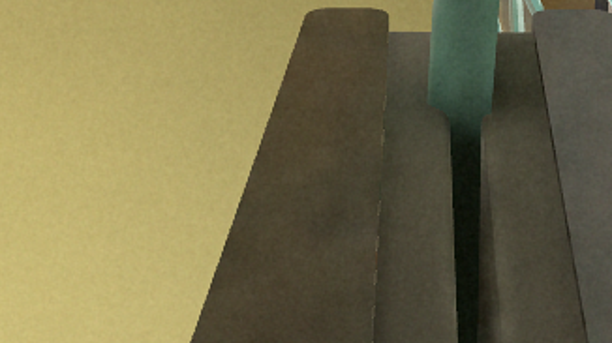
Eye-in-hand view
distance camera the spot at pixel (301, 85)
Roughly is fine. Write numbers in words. eight centimetres
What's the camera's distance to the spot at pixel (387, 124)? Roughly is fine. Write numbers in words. seven centimetres
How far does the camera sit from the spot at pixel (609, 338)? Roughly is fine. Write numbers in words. five centimetres
